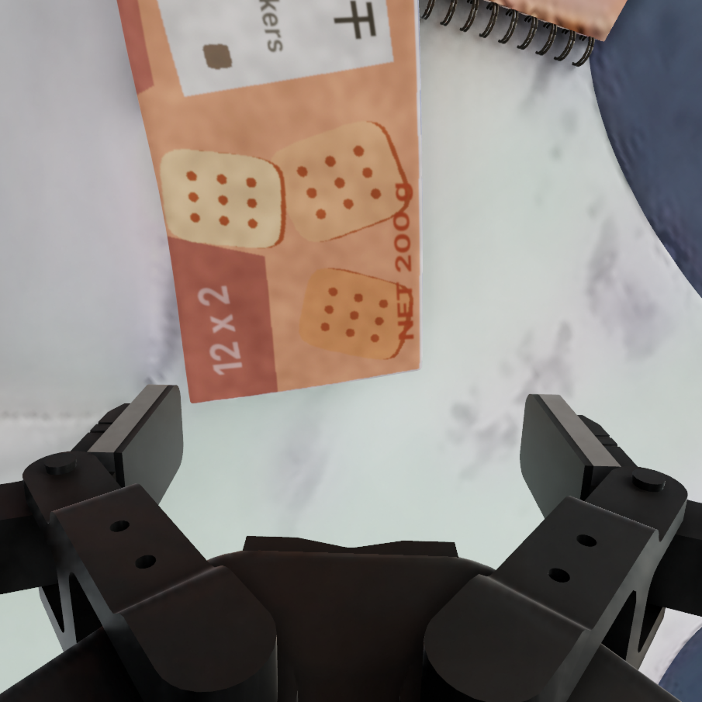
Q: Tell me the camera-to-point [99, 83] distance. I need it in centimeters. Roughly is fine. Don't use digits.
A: Twenty-one centimetres.
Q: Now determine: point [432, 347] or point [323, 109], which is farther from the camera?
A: Point [432, 347].
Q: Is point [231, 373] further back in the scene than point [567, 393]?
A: No.
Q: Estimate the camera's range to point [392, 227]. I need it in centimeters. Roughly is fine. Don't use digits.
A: Nineteen centimetres.
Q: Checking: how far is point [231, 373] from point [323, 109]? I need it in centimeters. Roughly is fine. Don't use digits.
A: Nine centimetres.
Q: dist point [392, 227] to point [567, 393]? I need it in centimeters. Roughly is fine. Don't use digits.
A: Fourteen centimetres.
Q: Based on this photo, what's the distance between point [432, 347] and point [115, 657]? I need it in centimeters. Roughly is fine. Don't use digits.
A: Twenty-one centimetres.
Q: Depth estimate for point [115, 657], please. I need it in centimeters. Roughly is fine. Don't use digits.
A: Seven centimetres.
